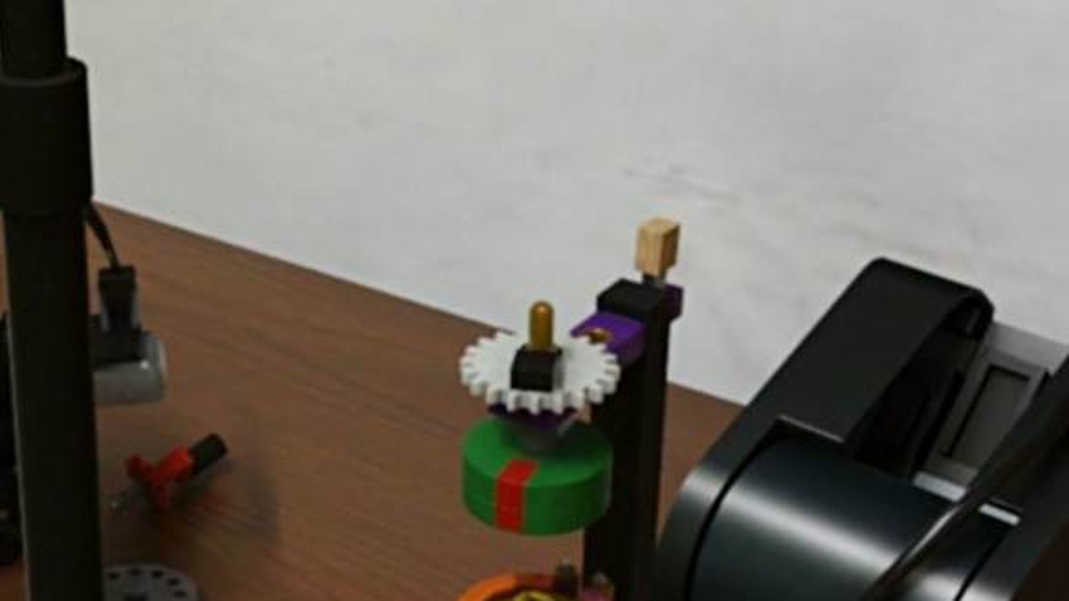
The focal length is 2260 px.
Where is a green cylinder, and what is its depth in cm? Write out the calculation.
Position in the image: (510, 495)
Endpoints: (462, 476), (610, 476)
Span in the image = 610 - 462 = 148 px
Real span ≈ 7.0 cm
Distance from the camera = focal length · real span / span in the image = 2260 · 7.0 / 148 = 106.9 cm
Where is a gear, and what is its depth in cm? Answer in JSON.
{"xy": [488, 372], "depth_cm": 105.8}
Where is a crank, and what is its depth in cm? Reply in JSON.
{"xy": [193, 458], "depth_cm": 140.2}
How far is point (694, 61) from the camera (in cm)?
144.6
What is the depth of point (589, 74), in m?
1.497
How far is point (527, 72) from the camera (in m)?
1.526
